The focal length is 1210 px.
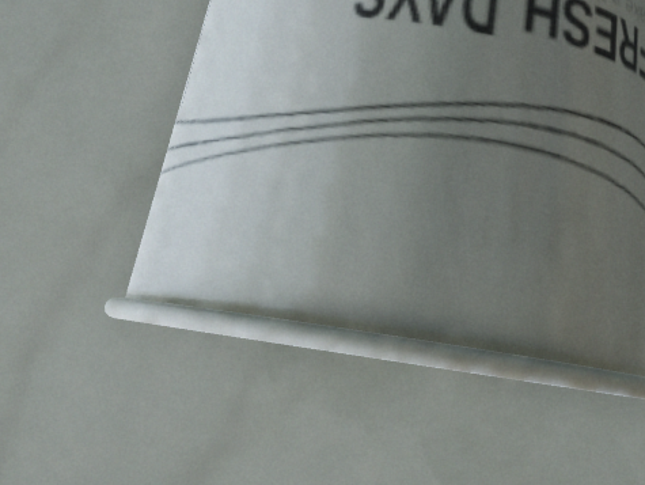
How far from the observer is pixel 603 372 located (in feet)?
0.436

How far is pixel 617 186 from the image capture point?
5.53 inches

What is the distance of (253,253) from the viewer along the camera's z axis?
0.134 m

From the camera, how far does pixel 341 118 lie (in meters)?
0.133

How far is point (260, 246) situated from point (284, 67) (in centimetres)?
2.1

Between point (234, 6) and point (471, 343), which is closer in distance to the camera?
point (471, 343)

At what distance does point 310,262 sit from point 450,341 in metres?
0.017

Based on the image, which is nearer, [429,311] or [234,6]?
[429,311]

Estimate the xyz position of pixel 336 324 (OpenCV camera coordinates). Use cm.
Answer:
(0.1, 0.9, 12.8)

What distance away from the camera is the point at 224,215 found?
0.137 m

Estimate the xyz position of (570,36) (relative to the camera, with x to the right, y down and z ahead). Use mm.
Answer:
(28, -24, 138)

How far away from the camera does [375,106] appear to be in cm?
13.3

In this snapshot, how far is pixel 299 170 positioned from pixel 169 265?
0.021m

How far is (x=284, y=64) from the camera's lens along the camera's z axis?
13.8 centimetres

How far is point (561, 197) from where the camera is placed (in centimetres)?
13.4

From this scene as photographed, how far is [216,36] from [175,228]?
0.082ft

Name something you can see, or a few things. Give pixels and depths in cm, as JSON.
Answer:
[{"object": "white cup", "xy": [327, 148], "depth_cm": 13.3}]
